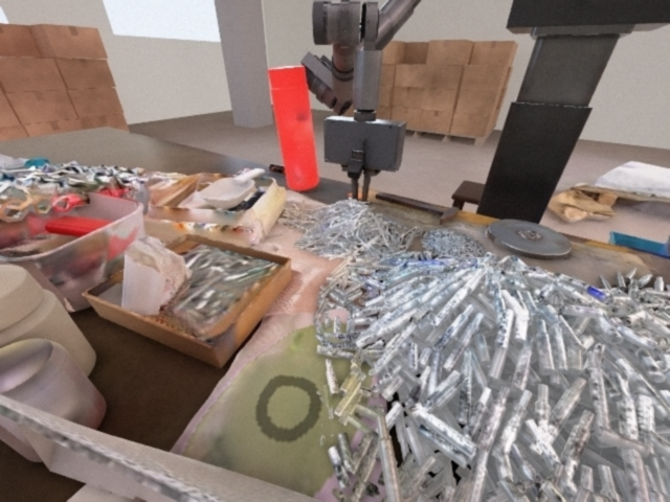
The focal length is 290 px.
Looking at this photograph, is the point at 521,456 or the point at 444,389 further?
the point at 444,389

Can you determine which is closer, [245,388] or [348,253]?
[245,388]

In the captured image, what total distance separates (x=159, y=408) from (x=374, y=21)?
57.0 cm

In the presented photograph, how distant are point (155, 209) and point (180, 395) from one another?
0.326 metres

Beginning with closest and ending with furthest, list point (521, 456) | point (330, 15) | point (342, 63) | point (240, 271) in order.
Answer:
point (521, 456) < point (240, 271) < point (330, 15) < point (342, 63)

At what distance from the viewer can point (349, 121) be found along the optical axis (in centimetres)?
53.2

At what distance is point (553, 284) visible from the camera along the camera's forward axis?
29.3cm

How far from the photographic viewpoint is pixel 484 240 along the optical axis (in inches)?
20.40

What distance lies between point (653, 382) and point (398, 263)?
278mm

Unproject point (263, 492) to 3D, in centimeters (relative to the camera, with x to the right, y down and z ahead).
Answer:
(-4.2, 14.0, 16.6)

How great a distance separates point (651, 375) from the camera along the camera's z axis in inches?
8.29

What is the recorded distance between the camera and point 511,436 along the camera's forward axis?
200 mm

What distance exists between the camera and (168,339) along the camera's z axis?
0.304m

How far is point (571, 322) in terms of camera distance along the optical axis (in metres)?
0.281

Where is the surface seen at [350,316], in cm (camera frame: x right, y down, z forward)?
(1.8, 7.9, 34.5)

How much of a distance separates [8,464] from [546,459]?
0.395 m

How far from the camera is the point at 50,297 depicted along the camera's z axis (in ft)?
0.838
